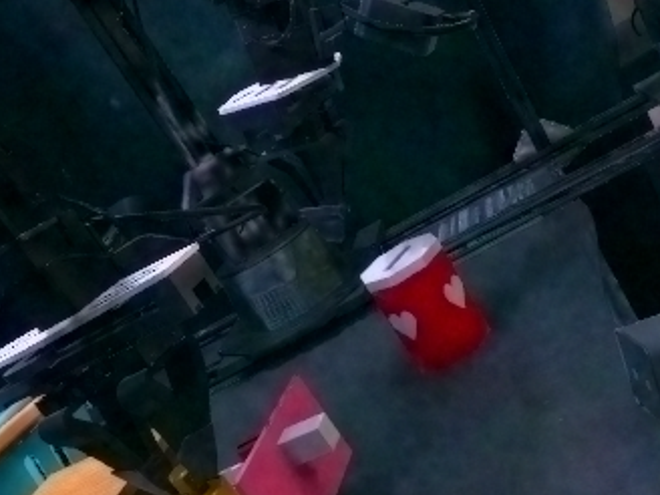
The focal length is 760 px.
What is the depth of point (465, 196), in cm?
93.7
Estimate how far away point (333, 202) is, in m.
0.52
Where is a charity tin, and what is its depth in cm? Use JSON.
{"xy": [427, 324], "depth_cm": 56.5}
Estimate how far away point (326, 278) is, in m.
0.82
